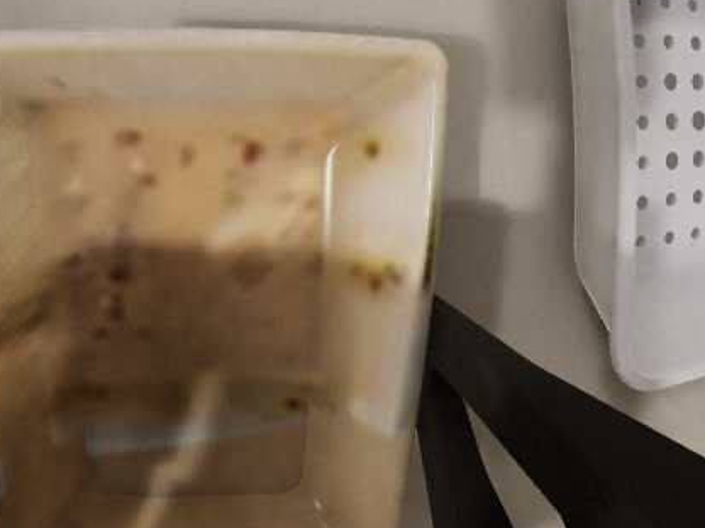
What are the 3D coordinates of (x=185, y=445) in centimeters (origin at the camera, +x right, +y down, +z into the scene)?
(-3.4, 3.9, 12.6)

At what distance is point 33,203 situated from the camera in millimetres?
100

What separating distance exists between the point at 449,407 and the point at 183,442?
5.6cm

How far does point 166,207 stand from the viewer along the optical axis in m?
0.112

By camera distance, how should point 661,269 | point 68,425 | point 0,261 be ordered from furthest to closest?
point 661,269 > point 68,425 > point 0,261

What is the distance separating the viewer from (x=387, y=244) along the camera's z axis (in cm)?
11.3

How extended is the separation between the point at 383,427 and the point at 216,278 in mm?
44

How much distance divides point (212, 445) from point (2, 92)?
0.083 metres

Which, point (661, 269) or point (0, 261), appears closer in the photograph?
point (0, 261)

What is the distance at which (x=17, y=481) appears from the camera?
0.104 m

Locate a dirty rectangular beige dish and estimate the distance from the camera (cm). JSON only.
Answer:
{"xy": [153, 461], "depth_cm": 12.5}

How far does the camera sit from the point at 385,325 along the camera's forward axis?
0.116 m

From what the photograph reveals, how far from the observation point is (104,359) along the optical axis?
4.58 inches

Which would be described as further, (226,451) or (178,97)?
(226,451)

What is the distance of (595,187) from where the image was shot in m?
0.151

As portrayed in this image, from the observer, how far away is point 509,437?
0.277ft

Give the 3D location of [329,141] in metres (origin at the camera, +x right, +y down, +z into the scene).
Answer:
(-0.004, -0.023, 0.115)

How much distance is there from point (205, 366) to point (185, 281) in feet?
0.060
